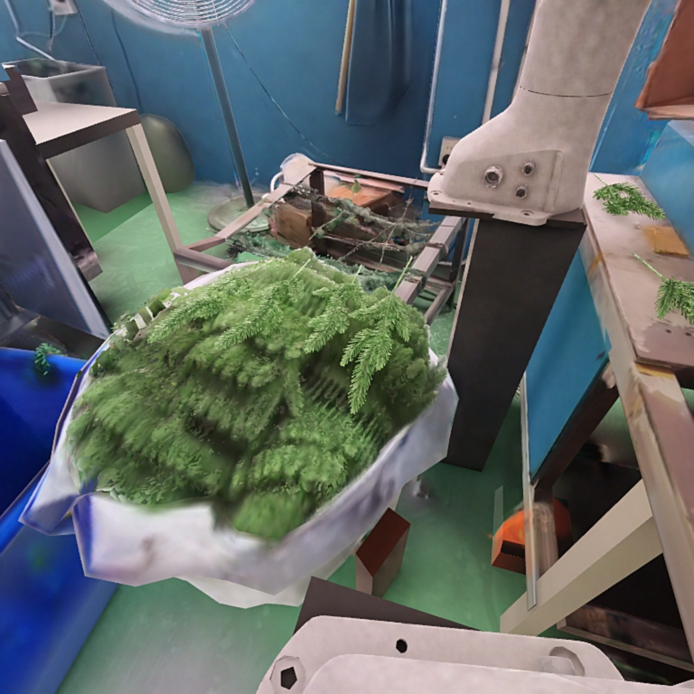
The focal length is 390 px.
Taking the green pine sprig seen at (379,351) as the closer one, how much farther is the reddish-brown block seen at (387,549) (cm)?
approx. 9.6 centimetres
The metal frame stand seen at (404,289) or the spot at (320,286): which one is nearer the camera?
the spot at (320,286)
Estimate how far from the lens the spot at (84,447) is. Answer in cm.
approx. 51.1 centimetres
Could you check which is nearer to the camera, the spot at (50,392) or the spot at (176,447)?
the spot at (176,447)
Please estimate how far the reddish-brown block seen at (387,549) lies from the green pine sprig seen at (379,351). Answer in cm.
approx. 33.8 centimetres
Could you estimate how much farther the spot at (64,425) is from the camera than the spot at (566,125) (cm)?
approx. 11.5 centimetres
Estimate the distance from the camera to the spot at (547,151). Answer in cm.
approx. 48.6 centimetres
